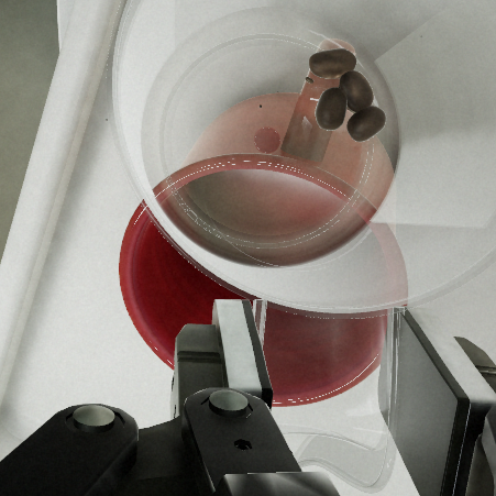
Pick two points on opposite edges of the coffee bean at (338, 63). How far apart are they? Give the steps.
Real size ~ 1.2 cm
Edges: (309, 63), (356, 63)
Apparent size = 356 - 309 = 47 px
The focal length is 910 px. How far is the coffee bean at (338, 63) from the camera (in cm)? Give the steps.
Distance from the camera = focal length * real size / apparent size = 910 * 1.2 / 47 = 23.2 cm
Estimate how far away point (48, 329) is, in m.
0.419
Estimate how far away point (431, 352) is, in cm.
14.5
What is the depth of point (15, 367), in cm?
43.1
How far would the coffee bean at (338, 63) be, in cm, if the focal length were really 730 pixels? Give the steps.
Distance from the camera = focal length * real size / apparent size = 730 * 1.2 / 47 = 18.6 cm
